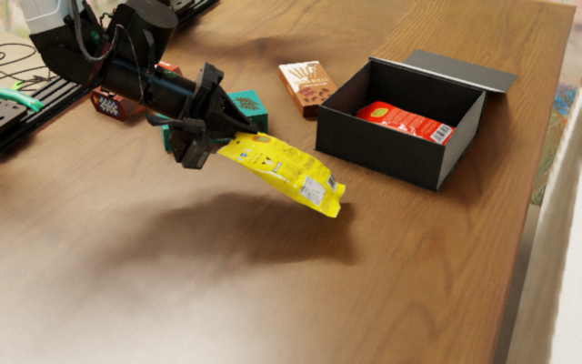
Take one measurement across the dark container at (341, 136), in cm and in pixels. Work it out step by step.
Actual span ≈ 22.6 cm
Edges: (341, 86), (477, 134)
Span in the image = √((477 - 341)² + (134 - 86)²) = 144 px
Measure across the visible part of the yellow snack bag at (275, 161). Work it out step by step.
Actual span ≈ 16.1 cm
Edges: (233, 136), (339, 200)
Span in the image = √((339 - 233)² + (200 - 136)²) = 124 px
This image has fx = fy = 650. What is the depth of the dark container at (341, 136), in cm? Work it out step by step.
Distance = focal length × actual span / span in the image = 650 × 22.6 / 144 = 102.0 cm
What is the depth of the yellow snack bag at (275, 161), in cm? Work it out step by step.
Distance = focal length × actual span / span in the image = 650 × 16.1 / 124 = 84.4 cm
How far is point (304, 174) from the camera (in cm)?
83.0
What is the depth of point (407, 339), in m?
0.709
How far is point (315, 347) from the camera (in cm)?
69.8
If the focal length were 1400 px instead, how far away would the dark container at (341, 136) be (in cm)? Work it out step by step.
Distance = focal length × actual span / span in the image = 1400 × 22.6 / 144 = 219.7 cm
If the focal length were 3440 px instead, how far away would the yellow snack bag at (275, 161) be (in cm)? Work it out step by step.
Distance = focal length × actual span / span in the image = 3440 × 16.1 / 124 = 446.6 cm
